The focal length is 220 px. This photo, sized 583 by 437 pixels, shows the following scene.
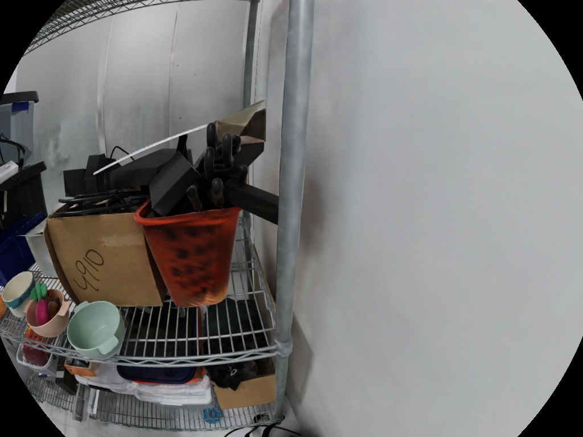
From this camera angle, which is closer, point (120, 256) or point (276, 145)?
point (120, 256)

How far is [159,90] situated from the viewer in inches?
36.10

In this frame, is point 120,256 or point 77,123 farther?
point 77,123

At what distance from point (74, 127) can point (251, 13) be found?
1260mm

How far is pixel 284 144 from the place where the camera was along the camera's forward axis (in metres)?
0.198

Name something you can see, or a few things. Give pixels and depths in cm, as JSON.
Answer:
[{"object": "orange container", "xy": [202, 235], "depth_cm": 29.7}, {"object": "mint green bowl", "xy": [101, 324], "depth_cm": 26.8}]

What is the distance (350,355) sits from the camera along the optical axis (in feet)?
0.883

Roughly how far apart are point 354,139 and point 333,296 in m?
0.226

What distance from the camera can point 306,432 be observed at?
53.1 centimetres

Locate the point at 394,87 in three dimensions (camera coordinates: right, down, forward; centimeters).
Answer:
(9.4, -11.9, 15.7)

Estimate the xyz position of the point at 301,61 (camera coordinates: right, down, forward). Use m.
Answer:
(0.009, -0.143, 0.161)

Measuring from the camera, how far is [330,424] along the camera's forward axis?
337mm

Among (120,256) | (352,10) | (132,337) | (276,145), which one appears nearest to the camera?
(352,10)

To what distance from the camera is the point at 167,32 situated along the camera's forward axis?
2.509ft

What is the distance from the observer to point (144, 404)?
57.2 centimetres

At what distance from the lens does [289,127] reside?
189 mm

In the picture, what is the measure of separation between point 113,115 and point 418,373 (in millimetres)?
1563

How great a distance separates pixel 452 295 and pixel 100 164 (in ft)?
1.949
